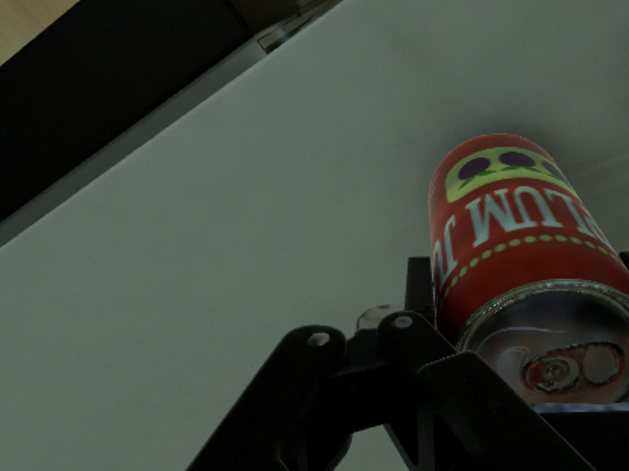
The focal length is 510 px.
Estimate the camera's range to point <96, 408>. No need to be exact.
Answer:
0.34 m
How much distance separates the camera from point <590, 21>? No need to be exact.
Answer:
0.19 m
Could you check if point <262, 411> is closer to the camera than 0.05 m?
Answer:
nope
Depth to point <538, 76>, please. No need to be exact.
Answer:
0.20 m
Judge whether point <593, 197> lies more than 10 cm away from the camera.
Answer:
yep
